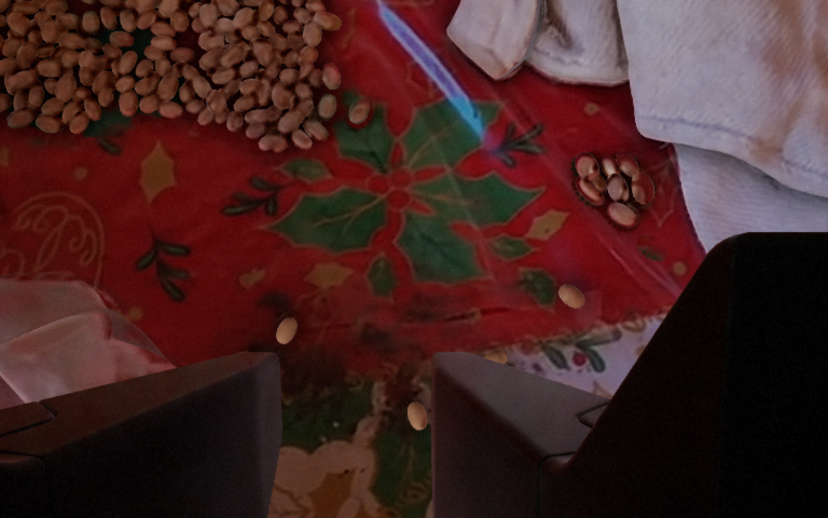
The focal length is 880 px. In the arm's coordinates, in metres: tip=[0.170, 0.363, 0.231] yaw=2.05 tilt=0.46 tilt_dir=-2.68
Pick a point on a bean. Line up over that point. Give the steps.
Bean: at (617, 212)
Going straight down, the gripper lands at: (388, 466)
Offset right in the image ≈ 0.078 m
Offset up in the image ≈ 0.086 m
Image right, in the arm's axes = (cos(yaw), sin(yaw)) = (cos(2.05), sin(2.05)) = (-0.461, 0.887)
Image up, in the arm's axes = (-sin(yaw), cos(yaw)) = (-0.887, -0.461)
Move = offset right × image right + offset up × image up = 0.078 × (-0.461, 0.887) + 0.086 × (-0.887, -0.461) = (-0.112, 0.030) m
Goal = tip + move = (0.170, 0.363) + (-0.112, 0.030) = (0.058, 0.393) m
Distance to move = √((-0.112)² + 0.030²) = 0.116 m
Lined up already (within 0.02 m)? 0.116 ≥ 0.02, so no
